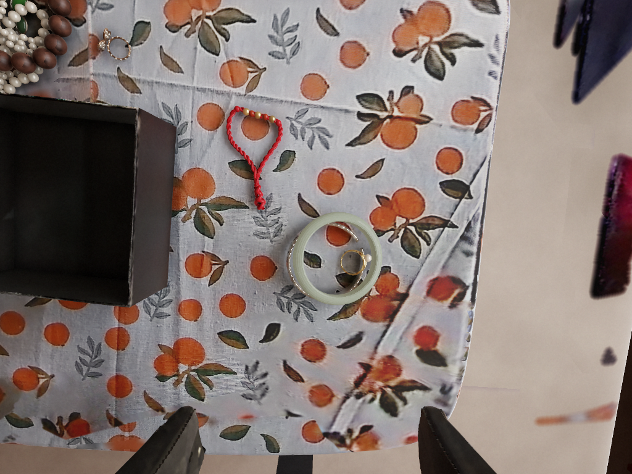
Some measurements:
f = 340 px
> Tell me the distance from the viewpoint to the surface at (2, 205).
0.264 m
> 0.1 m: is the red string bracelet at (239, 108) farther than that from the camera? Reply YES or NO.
YES
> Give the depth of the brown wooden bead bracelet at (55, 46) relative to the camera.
0.251 m
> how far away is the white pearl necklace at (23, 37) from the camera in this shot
0.252 m
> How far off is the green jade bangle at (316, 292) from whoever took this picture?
0.258 m
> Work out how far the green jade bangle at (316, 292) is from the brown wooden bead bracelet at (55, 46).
0.269 m
